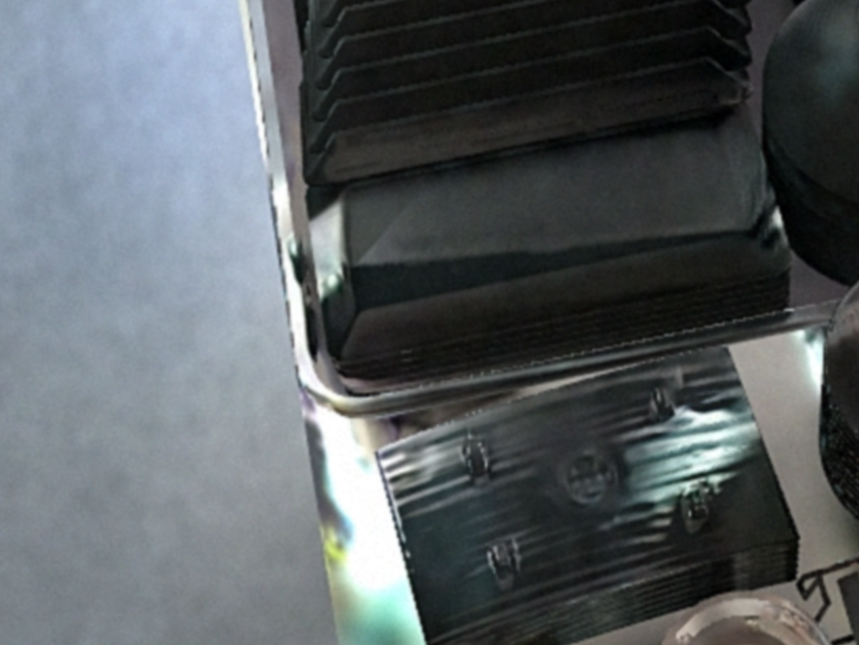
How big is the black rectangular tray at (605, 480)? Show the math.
Physical span ≈ 21.0 cm
Edges: (401, 549), (762, 437)
Span in pixels = √((762 − 401)² + (549 − 437)²) = 378 px
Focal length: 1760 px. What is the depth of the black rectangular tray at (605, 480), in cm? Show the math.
Depth = focal length × physical span / span in pixels = 1760 × 21.0 / 378 = 97.8 cm
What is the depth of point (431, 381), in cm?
106.4
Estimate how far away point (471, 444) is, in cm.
98.6
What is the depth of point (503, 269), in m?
1.023
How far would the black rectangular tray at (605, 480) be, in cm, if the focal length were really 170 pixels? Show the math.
Depth = focal length × physical span / span in pixels = 170 × 21.0 / 378 = 9.4 cm
